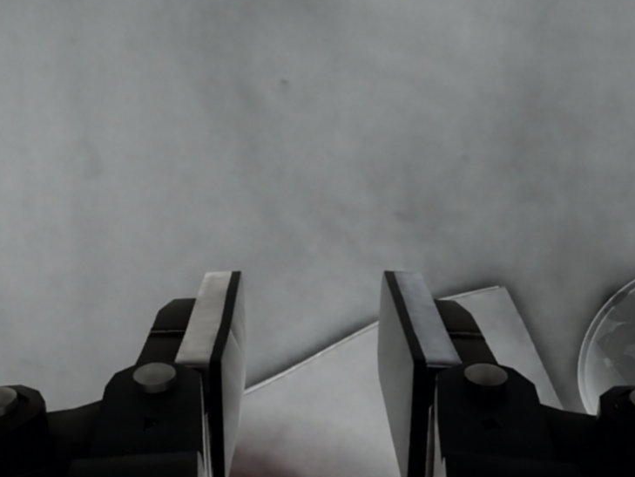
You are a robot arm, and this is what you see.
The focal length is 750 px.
Point [290, 154] lies at roughly 23.2 centimetres from the camera.
Of point [93, 404] and point [298, 392], the camera is farther from point [298, 392].
The scene depth at point [324, 1] is 21.9 centimetres.
Point [142, 196] sits 23.5 centimetres from the camera.
